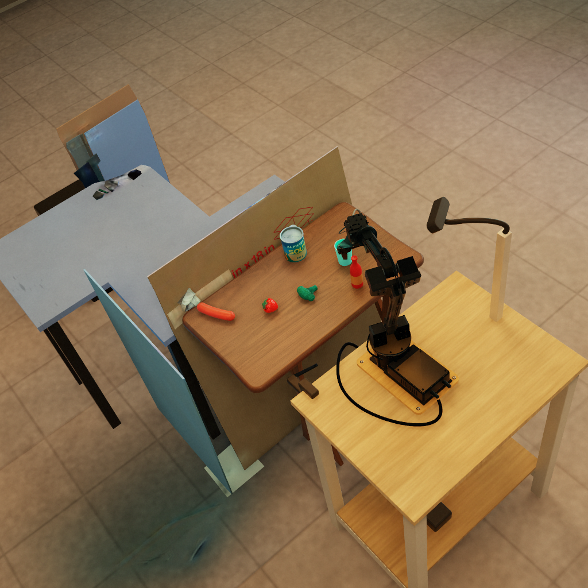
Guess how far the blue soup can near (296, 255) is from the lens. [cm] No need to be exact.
Depth: 206 cm.
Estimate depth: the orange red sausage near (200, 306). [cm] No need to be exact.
Somewhere near 199 cm.
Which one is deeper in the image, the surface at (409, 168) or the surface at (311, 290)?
It would be the surface at (409, 168).
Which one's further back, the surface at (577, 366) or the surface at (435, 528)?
The surface at (435, 528).
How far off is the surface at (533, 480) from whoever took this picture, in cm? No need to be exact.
About 222 cm from the camera.
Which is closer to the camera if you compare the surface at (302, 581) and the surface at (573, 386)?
Going with the surface at (573, 386).
